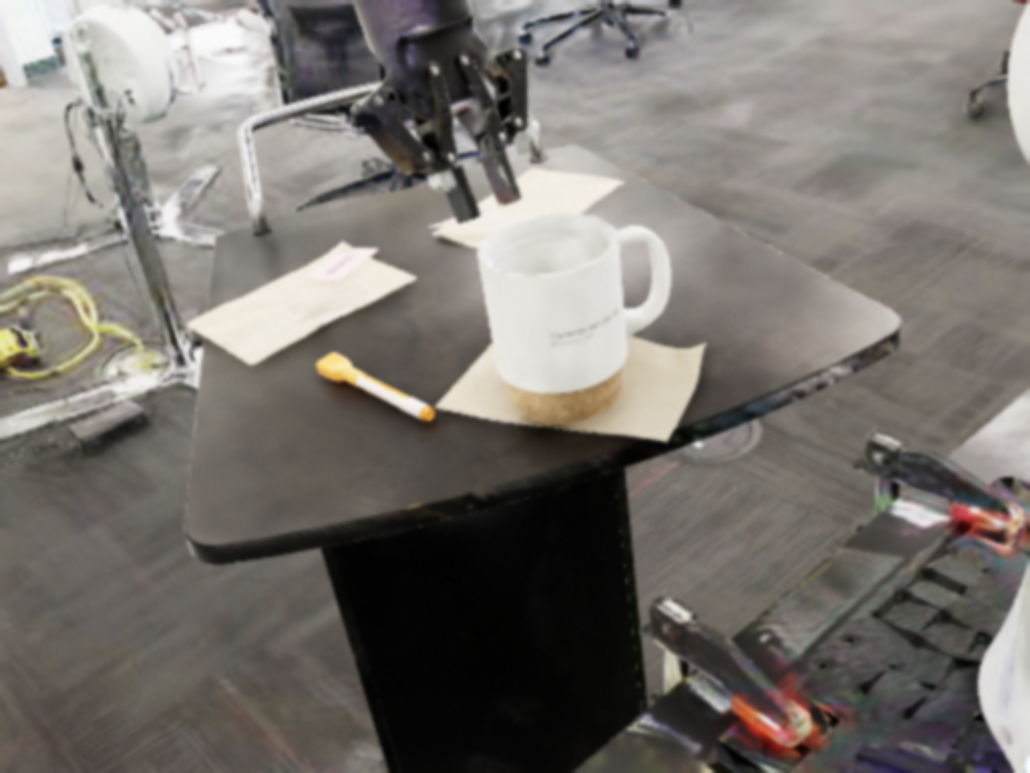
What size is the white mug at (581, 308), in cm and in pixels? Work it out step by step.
Physical size ≈ 13.3 cm
Opposite edges: (565, 213), (600, 414)
Size in pixels = √((600 - 565)² + (414 - 213)²) = 204 px
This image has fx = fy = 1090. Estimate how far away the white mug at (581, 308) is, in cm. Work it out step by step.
Distance from the camera = focal length · physical size / size in pixels = 1090 · 13.3 / 204 = 71.1 cm
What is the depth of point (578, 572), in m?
1.297
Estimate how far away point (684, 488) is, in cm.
220.9
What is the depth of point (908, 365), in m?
2.484
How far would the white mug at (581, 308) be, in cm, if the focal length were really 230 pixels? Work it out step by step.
Distance from the camera = focal length · physical size / size in pixels = 230 · 13.3 / 204 = 15.0 cm
